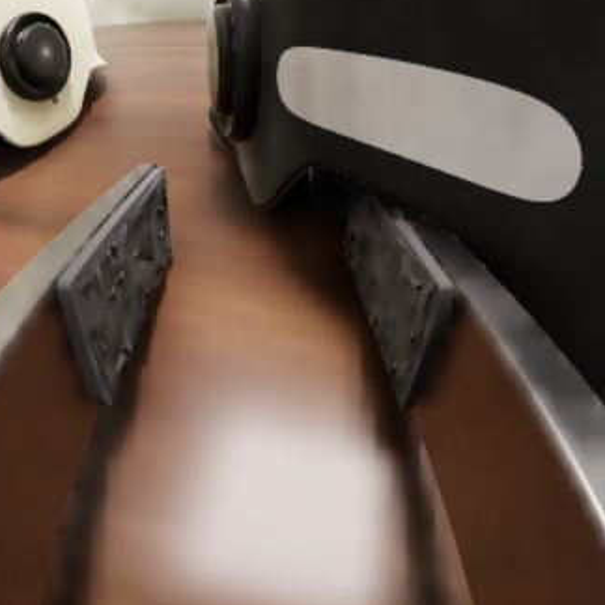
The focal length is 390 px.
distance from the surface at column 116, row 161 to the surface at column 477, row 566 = 150 millimetres
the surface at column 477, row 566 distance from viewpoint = 34 millimetres
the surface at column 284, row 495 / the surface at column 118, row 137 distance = 147 millimetres
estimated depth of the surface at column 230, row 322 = 83 millimetres
